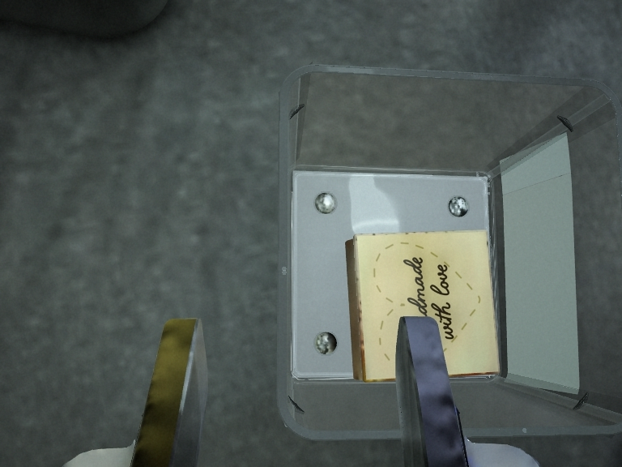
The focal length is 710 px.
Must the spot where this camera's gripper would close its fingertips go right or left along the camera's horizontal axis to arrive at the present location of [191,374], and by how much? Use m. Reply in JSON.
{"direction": "left", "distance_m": 0.019}

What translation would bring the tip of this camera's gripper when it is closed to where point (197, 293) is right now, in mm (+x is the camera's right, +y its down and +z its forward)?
(-39, -2, 113)

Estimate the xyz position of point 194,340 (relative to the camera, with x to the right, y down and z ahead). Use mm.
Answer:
(-21, 20, 130)

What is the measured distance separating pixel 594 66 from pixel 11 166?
0.766ft

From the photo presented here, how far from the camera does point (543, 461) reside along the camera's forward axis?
0.265 m

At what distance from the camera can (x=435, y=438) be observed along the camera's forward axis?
0.369 feet

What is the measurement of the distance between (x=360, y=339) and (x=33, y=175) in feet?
0.430

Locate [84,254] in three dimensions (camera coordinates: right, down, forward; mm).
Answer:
(-82, 8, 256)

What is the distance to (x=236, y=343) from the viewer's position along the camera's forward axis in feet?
0.841

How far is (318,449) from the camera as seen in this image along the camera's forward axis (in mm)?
257

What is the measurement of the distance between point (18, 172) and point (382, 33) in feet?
0.488

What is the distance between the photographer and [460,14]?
28.9cm

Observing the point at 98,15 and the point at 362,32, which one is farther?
the point at 362,32

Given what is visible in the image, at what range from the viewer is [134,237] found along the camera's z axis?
258 millimetres

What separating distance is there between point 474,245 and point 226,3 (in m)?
0.133

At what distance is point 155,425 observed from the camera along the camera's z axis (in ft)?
0.378

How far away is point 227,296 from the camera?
0.258 metres

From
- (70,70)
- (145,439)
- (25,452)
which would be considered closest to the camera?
(145,439)

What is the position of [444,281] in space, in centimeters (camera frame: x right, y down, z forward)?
(4.6, 1.7, 24.5)

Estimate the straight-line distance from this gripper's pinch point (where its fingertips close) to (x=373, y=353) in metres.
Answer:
0.099

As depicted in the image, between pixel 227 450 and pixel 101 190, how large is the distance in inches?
4.10

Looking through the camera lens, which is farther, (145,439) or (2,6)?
(2,6)

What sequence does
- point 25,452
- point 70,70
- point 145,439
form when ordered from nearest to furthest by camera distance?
1. point 145,439
2. point 25,452
3. point 70,70

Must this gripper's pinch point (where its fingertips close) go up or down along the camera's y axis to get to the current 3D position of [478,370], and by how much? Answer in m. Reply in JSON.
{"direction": "down", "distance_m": 0.024}

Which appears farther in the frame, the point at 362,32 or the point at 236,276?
the point at 362,32

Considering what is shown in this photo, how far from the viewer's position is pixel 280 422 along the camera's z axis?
25.6 centimetres
